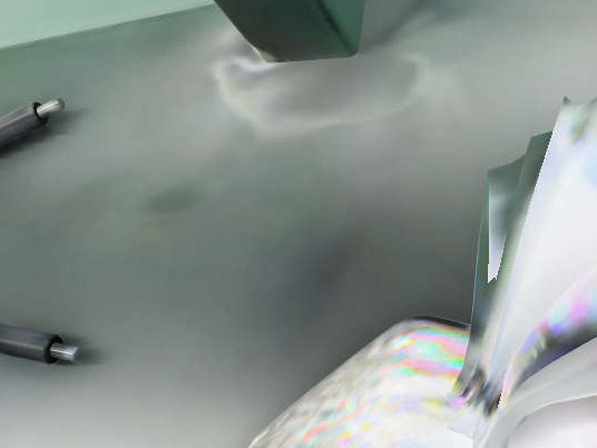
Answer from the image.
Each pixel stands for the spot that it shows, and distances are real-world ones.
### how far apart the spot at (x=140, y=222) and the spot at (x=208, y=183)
32 mm

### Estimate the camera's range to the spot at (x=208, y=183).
301 mm

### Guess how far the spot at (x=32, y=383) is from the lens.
303 mm

